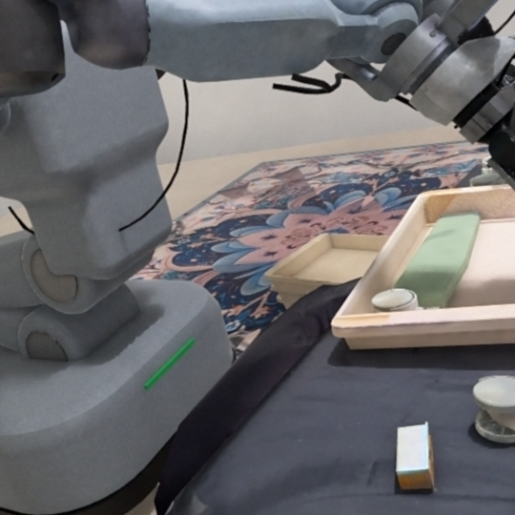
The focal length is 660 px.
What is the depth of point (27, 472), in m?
1.023
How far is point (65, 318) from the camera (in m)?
1.149
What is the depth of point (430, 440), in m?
0.528
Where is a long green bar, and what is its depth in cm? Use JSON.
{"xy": [444, 261], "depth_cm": 78.8}
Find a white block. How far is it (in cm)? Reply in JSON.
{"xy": [417, 444], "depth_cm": 51.0}
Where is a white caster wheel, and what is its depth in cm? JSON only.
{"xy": [502, 402], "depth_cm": 50.2}
